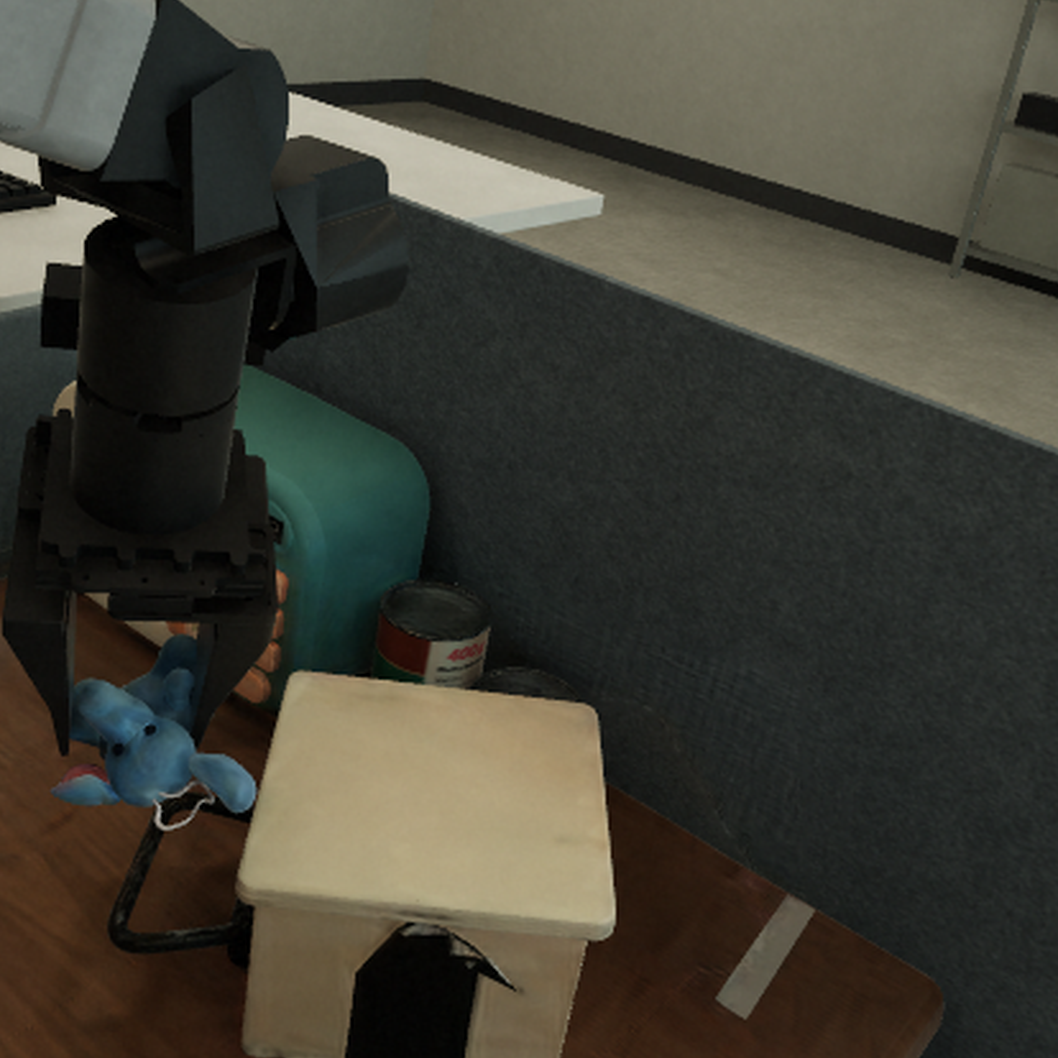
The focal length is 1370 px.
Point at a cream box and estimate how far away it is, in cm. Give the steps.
Position in the image: (451, 808)
Edges: (253, 915), (584, 954)
Apparent size = √((584 - 253)² + (954 - 915)²) = 333 px
Real size ≈ 13.1 cm
Distance = focal length · real size / apparent size = 1370 · 13.1 / 333 = 53.9 cm
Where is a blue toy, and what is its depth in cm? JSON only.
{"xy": [141, 778], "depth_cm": 52.1}
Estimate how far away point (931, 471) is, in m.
0.614
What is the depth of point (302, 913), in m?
0.535
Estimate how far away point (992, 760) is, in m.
0.629
